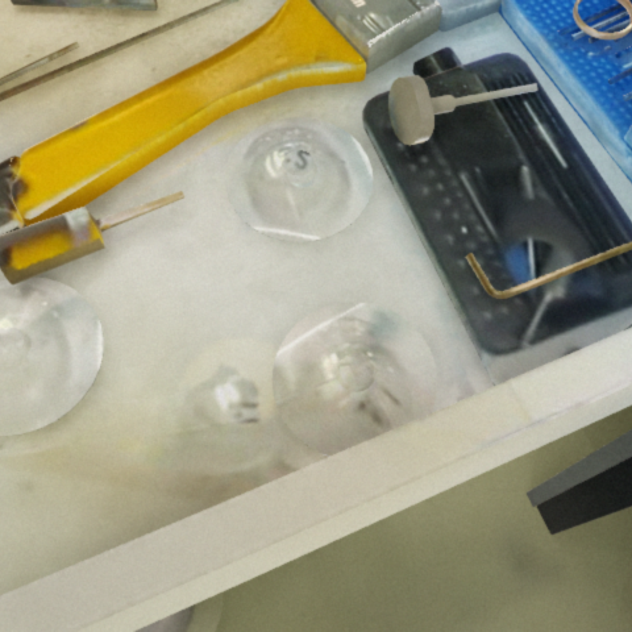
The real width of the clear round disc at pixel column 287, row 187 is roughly 0.05 metres.
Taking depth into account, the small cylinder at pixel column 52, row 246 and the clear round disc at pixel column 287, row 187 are 0.07 metres apart.
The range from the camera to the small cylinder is 0.21 metres.
